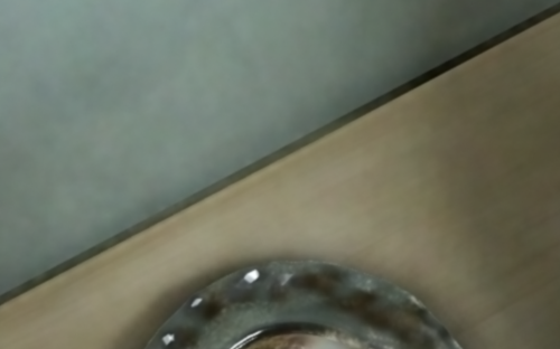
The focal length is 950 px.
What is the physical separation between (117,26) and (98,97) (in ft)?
0.071

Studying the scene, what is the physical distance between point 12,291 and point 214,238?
0.193 ft

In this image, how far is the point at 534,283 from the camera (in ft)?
0.813

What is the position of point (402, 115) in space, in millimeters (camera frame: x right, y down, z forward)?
(36, -17, 278)

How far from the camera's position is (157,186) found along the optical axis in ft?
0.869

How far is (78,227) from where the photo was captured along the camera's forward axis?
26.2cm

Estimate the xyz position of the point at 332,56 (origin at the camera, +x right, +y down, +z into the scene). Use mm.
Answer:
(14, -31, 258)

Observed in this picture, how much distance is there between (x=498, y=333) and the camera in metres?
0.242

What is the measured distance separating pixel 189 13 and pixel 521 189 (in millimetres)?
105

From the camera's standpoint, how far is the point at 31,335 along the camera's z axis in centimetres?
25.7

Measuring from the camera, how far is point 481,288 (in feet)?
0.816

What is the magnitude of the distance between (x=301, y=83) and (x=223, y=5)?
4.6cm

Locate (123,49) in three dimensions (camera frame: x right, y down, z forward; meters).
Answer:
(-0.035, -0.028, 0.216)

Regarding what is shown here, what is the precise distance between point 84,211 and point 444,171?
0.326ft

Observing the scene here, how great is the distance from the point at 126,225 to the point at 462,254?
0.095 metres

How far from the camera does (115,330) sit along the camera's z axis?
0.255 metres

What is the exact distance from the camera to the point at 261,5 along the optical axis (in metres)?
0.227

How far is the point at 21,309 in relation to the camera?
0.858 ft
